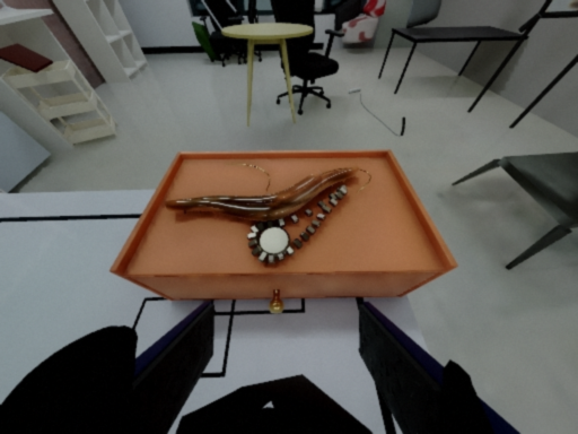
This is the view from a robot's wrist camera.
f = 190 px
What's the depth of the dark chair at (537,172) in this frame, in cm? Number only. 92
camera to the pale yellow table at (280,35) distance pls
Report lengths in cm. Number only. 138
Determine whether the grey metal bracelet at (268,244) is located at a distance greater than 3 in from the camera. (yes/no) yes
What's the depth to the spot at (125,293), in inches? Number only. 8
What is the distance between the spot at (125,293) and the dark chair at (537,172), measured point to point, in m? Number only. 1.61
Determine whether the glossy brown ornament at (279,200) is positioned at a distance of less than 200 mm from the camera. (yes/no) yes
